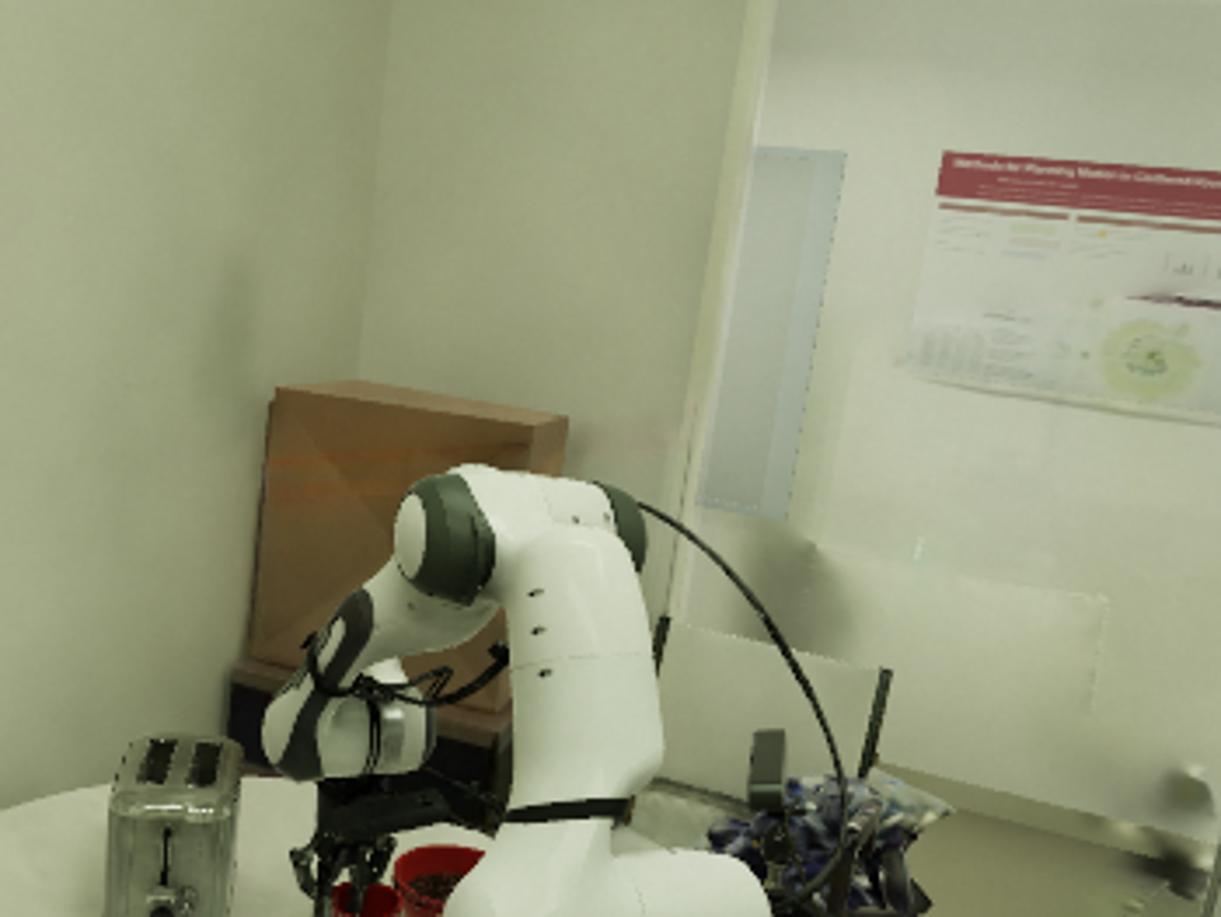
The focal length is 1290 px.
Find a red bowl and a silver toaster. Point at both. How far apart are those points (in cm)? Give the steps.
Red bowl: at (437, 862), depth: about 173.8 cm
Silver toaster: at (179, 803), depth: about 151.5 cm
Difference in the image plane: about 32.5 cm
Depth difference = 173.8 - 151.5 = 22.3 cm
Straight-line distance = sqrt(difference in the image plane^2 + depth difference^2) = sqrt(32.5^2 + 22.3^2) = 39.4 cm
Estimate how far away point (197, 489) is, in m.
2.290
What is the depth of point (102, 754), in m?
2.176
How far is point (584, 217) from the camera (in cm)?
252.0
